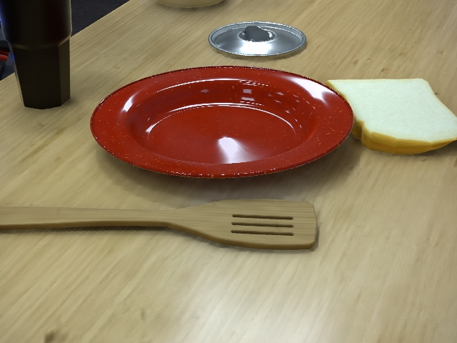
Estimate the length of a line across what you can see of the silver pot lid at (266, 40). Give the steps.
Real span ≈ 12.1 cm
Edges: (208, 40), (306, 40)
Apparent span = 306 − 208 = 98 px
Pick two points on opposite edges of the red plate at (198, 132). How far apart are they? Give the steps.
Real span ≈ 25.4 cm
Edges: (89, 121), (353, 121)
Apparent span = 353 − 89 = 264 px
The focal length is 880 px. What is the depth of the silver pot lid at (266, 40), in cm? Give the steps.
Depth = focal length × real span / apparent span = 880 × 12.1 / 98 = 108.7 cm
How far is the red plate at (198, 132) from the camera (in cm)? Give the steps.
Depth = focal length × real span / apparent span = 880 × 25.4 / 264 = 84.7 cm
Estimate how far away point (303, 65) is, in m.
1.039
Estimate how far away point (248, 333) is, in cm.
61.2
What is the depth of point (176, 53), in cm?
107.3
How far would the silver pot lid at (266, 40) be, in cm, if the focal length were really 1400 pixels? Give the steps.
Depth = focal length × real span / apparent span = 1400 × 12.1 / 98 = 172.9 cm
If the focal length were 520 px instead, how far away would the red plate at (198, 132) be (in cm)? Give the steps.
Depth = focal length × real span / apparent span = 520 × 25.4 / 264 = 50.0 cm
